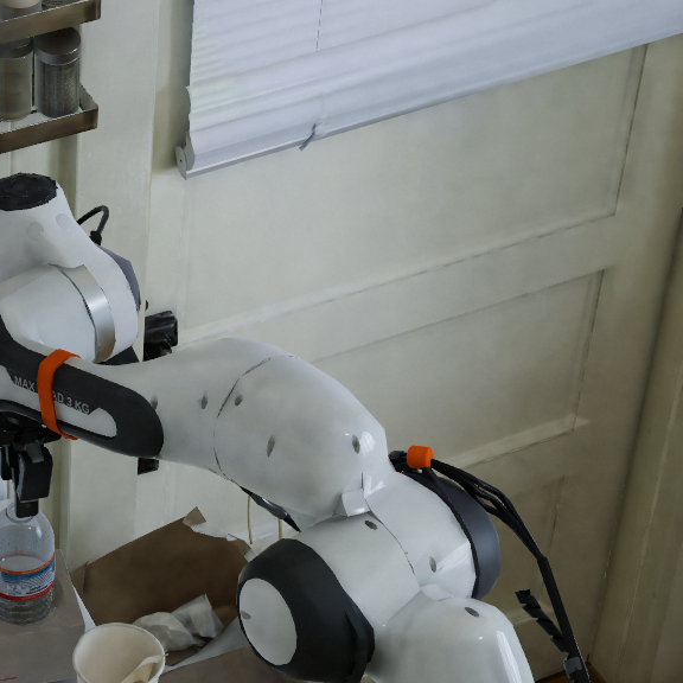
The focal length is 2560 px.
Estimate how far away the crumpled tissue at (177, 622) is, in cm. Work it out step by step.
Physical size ≈ 4.0 cm
Opposite edges: (173, 611), (185, 644)
Apparent size = √((185 − 173)² + (644 − 611)²) = 35 px
Depth = focal length × physical size ÷ apparent size = 2560 × 4.0 ÷ 35 = 292.6 cm
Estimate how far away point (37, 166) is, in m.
2.59
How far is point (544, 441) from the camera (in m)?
3.49
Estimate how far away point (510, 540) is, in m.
3.61
